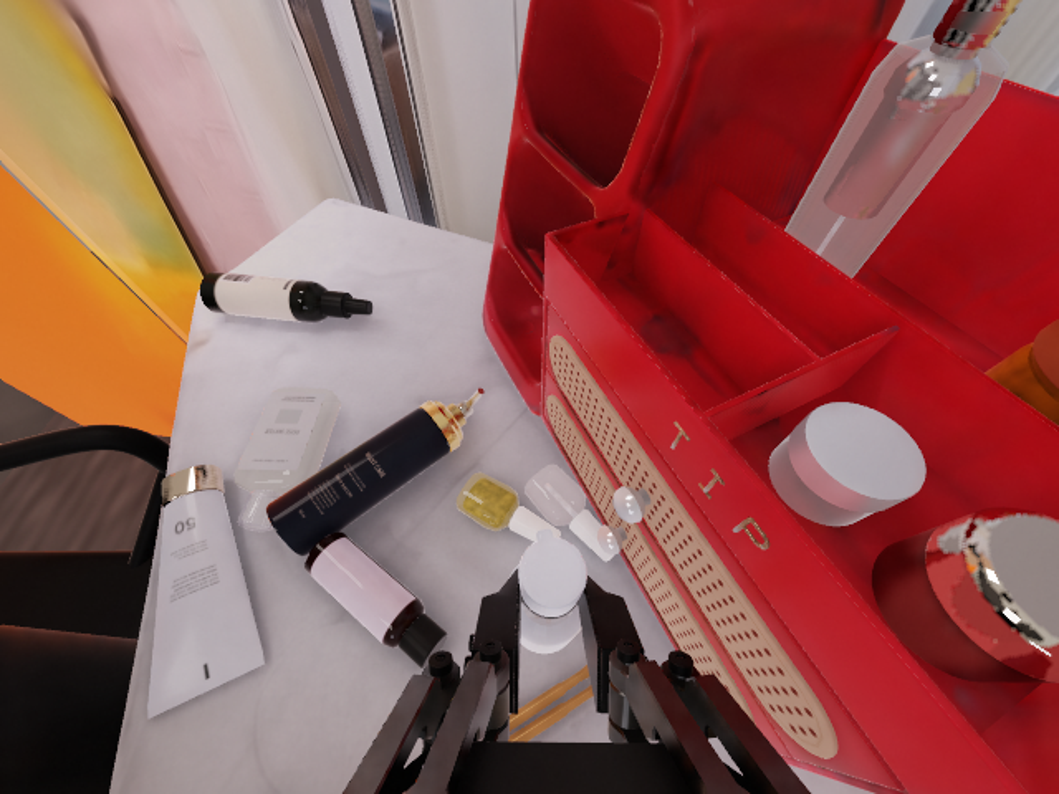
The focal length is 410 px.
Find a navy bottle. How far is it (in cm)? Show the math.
Pixel: (325, 498)
Edges: (340, 456), (376, 506)
Span in pixels = sqrt((376 - 340)**2 + (506 - 456)**2) = 62 px
Actual span ~ 4.2 cm
Distance from the camera = focal length * actual span / span in pixels = 410 * 4.2 / 62 = 27.8 cm
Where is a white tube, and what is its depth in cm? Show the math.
Pixel: (196, 640)
Edges: (157, 602), (253, 610)
Span in pixels = sqrt((253 - 157)**2 + (610 - 602)**2) = 96 px
Actual span ~ 5.8 cm
Distance from the camera = focal length * actual span / span in pixels = 410 * 5.8 / 96 = 24.8 cm
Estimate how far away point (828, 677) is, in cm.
11.9
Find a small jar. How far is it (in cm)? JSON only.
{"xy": [910, 606], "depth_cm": 11.9}
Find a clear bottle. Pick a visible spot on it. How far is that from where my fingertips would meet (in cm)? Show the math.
Where the fingertips would meet: pixel (548, 574), depth ~ 17.8 cm
Clear bottle: pixel (932, 76), depth ~ 13.7 cm
Forward = object depth - fingertip depth = 13.7 - 17.8 = -4.1 cm
Right of the fingertips ~ 12.5 cm
Down from the fingertips ~ -18.2 cm
Total distance = sqrt(forward**2 + right**2 + down**2) = sqrt((-4.1)**2 + 12.5**2 + (-18.2)**2) = 22.5 cm
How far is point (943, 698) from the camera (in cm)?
8.9
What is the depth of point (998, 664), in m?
0.105
